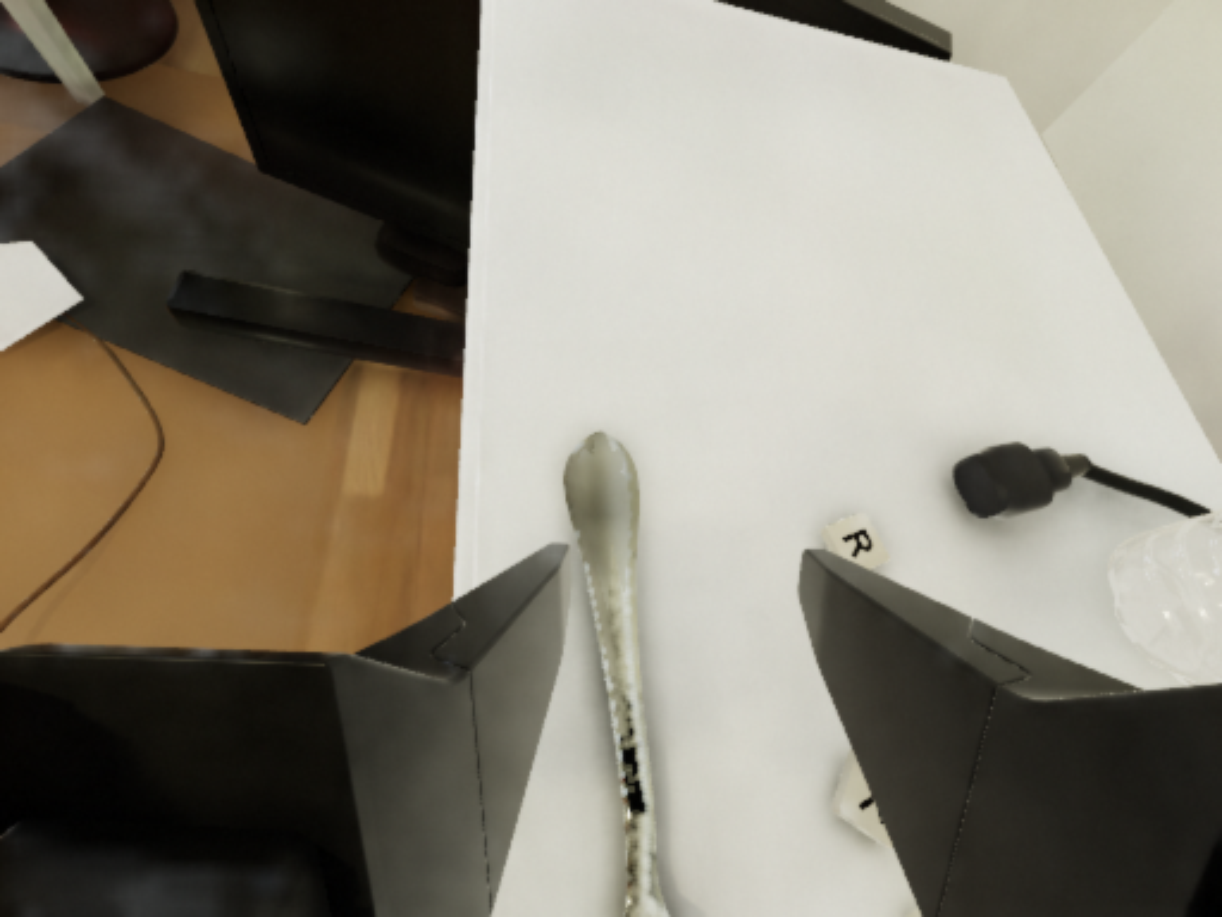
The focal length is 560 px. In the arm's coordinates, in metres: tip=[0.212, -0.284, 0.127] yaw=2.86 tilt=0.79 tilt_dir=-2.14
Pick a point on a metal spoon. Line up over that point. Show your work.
Metal spoon: pixel (595, 509)
Spot straight below the gripper: (610, 619)
Gap right in the image ≈ -0.006 m
Gap up in the image ≈ 0.034 m
Image right, in the arm's axes = (cos(yaw), sin(yaw)) = (cos(2.86), sin(2.86)) = (-0.961, 0.278)
Image up, in the arm's axes = (-sin(yaw), cos(yaw)) = (-0.278, -0.961)
Move = gap right × image right + gap up × image up = -0.006 × (-0.961, 0.278) + 0.034 × (-0.278, -0.961) = (-0.004, -0.034) m
Target = tip + move = (0.212, -0.284) + (-0.004, -0.034) = (0.208, -0.318) m
Length of the move = √((-0.004)² + (-0.034)²) = 0.034 m
Lined up before the move (within 0.02 m)? 0.034 ≥ 0.02, so no
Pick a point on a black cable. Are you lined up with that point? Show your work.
Black cable: pixel (994, 490)
Spot straight below the gripper: (610, 619)
Gap right in the image ≈ 0.142 m
Gap up in the image ≈ 0.055 m
Image right, in the arm's axes = (cos(yaw), sin(yaw)) = (cos(2.86), sin(2.86)) = (-0.961, 0.278)
Image up, in the arm's axes = (-sin(yaw), cos(yaw)) = (-0.278, -0.961)
Move = gap right × image right + gap up × image up = 0.142 × (-0.961, 0.278) + 0.055 × (-0.278, -0.961) = (-0.152, -0.013) m
Target = tip + move = (0.212, -0.284) + (-0.152, -0.013) = (0.060, -0.297) m
Length of the move = √((-0.152)² + (-0.013)²) = 0.153 m
Lined up (within 0.02 m)? 0.153 ≥ 0.02, so no
